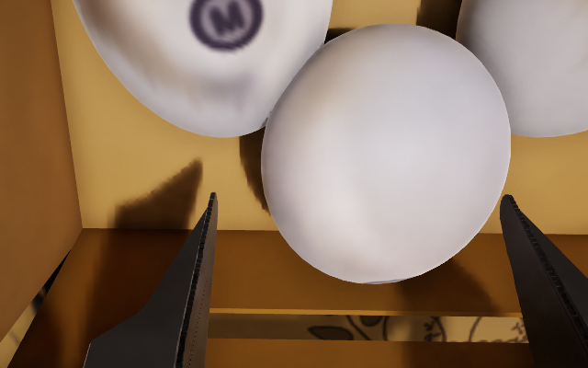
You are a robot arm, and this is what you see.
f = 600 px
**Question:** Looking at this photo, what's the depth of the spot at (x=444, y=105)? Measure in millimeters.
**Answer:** 86 mm.

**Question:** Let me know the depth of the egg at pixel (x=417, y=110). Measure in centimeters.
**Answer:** 8.6 cm.

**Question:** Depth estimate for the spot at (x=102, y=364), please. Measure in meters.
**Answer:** 0.072 m.

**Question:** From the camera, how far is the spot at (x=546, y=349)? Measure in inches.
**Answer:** 3.5 in.

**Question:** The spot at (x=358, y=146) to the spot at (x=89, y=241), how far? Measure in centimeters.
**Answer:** 8.3 cm.

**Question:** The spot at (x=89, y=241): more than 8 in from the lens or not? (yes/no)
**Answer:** No.

